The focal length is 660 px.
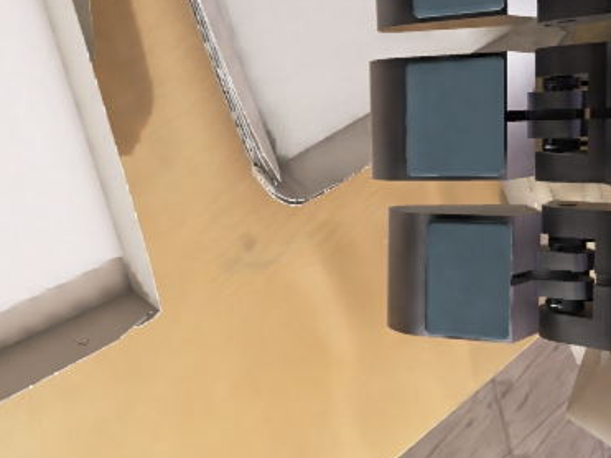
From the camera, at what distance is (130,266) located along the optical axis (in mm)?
396

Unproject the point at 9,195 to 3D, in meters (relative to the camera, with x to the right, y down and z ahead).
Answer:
(-0.165, -0.019, 0.356)

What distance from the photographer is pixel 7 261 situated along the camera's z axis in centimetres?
36.4

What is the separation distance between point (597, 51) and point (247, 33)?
39.3cm

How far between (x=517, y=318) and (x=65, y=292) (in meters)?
0.316

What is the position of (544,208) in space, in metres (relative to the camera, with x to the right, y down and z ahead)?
(0.047, -0.004, 0.134)

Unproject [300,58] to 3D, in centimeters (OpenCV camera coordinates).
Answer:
(-0.4, -13.7, 51.9)

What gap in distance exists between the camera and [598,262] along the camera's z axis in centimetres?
12.8

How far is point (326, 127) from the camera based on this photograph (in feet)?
1.799

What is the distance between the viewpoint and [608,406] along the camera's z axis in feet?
1.161

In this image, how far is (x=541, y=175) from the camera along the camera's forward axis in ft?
0.442

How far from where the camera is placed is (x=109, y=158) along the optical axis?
1.162 ft

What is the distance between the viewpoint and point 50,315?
38.5 centimetres

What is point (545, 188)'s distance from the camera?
2.168 ft

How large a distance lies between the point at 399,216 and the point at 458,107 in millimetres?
24
